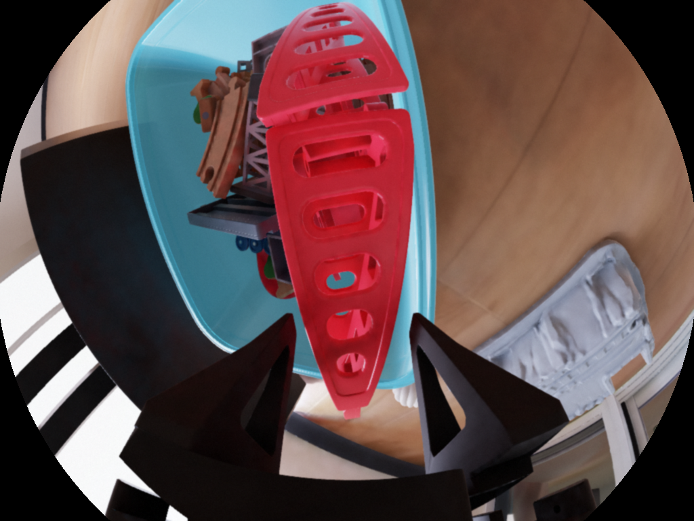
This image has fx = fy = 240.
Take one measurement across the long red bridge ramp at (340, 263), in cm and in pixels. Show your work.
True size: about 3.9 cm
Opposite edges: (289, 271), (407, 254)
Size in pixels = sqrt((407 - 289)^2 + (271 - 254)^2) = 119 px
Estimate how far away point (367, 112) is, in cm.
7.1
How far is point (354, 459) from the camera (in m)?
0.517
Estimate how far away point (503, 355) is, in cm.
25.1
